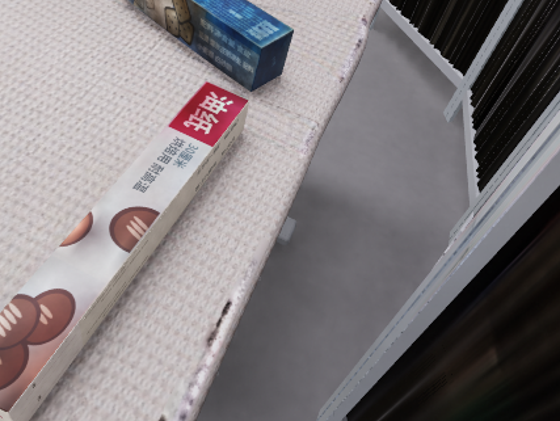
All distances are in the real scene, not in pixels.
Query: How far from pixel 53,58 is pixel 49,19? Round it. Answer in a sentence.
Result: I get 6 cm.
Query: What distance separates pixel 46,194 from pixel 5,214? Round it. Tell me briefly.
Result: Around 3 cm, point to point.
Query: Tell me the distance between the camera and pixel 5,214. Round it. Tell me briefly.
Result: 40 cm or so.
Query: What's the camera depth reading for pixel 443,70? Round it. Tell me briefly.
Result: Roughly 177 cm from the viewpoint.
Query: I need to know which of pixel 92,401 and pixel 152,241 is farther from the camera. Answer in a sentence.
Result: Pixel 152,241 is further.
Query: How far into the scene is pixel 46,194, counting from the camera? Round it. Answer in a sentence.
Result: It's roughly 42 cm from the lens.
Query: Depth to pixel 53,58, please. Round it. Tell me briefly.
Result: About 51 cm.
